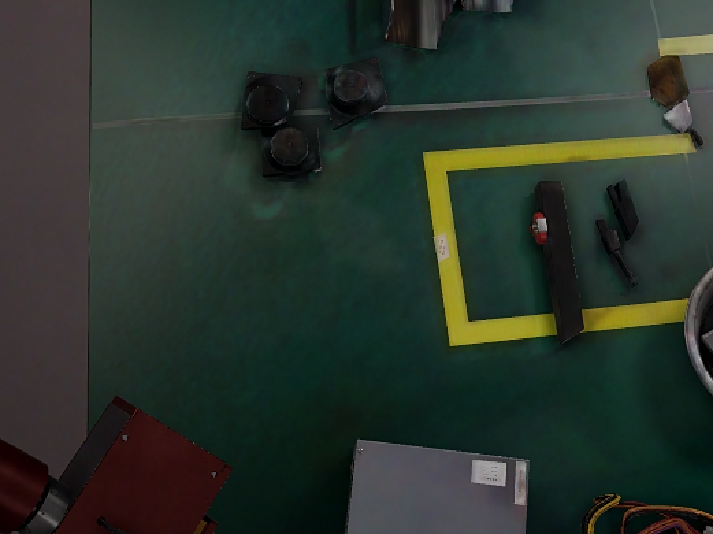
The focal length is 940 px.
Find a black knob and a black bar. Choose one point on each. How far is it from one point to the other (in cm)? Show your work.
Black knob: pixel (278, 151), depth ≈ 90.2 cm
Black bar: pixel (556, 229), depth ≈ 89.6 cm
Gap across the image ≈ 27.5 cm
Depth gap = 90.2 − 89.6 = 0.6 cm
Distance = √(gap across the image² + depth gap²) = √(27.5² + 0.6²) = 27.5 cm
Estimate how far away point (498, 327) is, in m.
0.89
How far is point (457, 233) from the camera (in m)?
0.92
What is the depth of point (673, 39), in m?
0.99
